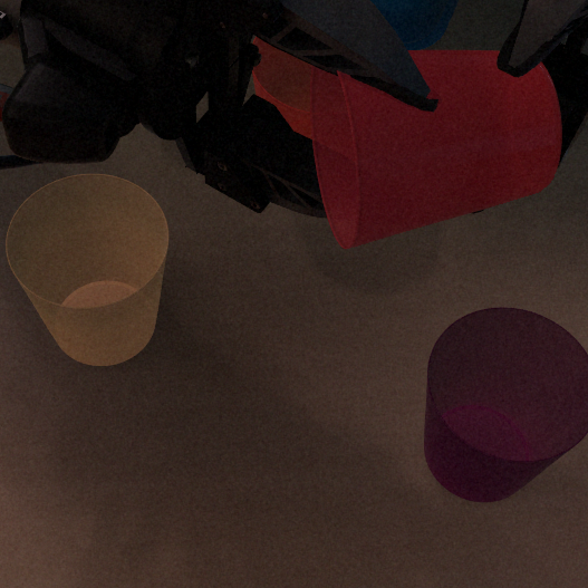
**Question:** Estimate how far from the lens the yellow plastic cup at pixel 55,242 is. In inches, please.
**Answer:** 22.1

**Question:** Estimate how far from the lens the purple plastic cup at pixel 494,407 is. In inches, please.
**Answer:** 22.4

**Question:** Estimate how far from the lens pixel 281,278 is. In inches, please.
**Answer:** 23.9

